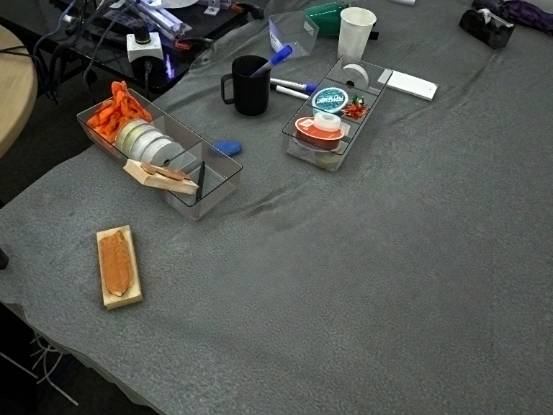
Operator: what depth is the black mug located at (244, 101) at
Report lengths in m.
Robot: roughly 0.855 meters
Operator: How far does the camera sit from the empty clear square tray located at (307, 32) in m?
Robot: roughly 0.983 meters
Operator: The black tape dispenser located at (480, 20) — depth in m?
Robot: roughly 1.143 meters
